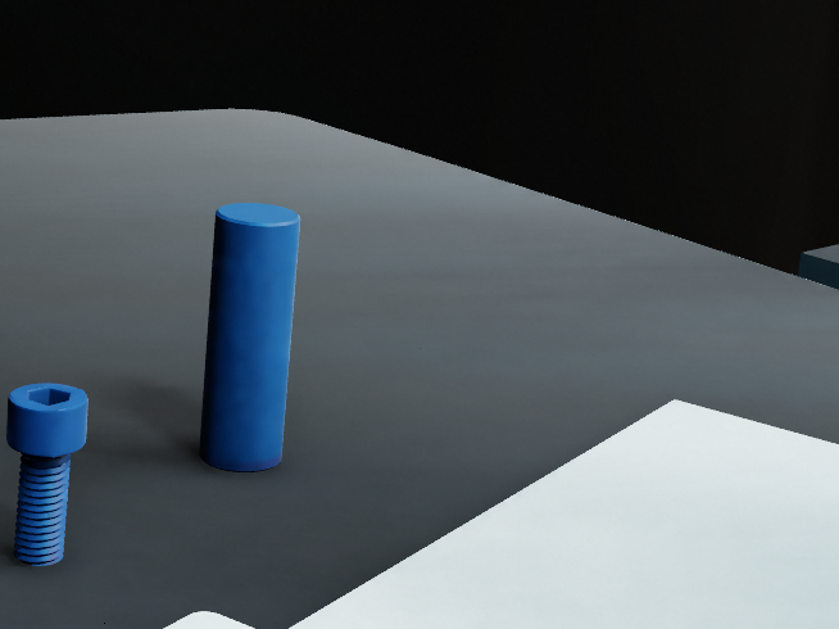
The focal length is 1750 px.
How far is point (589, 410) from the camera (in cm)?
38.6
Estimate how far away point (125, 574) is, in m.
0.288
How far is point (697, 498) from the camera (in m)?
0.325
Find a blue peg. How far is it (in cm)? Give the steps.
Pixel: (249, 407)
Endpoints: (239, 472), (258, 203)
Apparent size = √((258 - 239)² + (472 - 203)²) = 270 px
Actual size ≈ 5.1 cm
Depth = focal length · actual size / apparent size = 1750 · 5.1 / 270 = 33.1 cm
